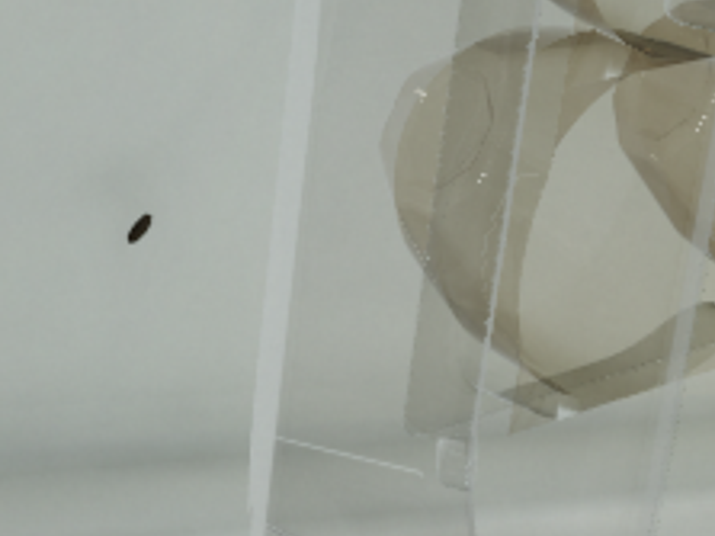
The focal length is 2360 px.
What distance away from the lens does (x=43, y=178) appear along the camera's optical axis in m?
0.295

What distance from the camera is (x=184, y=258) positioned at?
317mm

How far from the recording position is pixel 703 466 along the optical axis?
385mm

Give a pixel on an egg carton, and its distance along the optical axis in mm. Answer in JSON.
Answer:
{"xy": [533, 152], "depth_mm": 178}

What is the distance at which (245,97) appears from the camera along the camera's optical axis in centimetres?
31.4

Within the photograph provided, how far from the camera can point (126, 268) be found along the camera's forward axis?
1.019 feet

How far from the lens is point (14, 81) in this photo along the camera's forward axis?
0.941 feet

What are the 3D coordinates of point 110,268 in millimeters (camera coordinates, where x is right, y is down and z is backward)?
(-32, 0, -309)

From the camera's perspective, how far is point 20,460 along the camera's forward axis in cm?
30.6

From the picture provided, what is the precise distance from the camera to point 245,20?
309mm
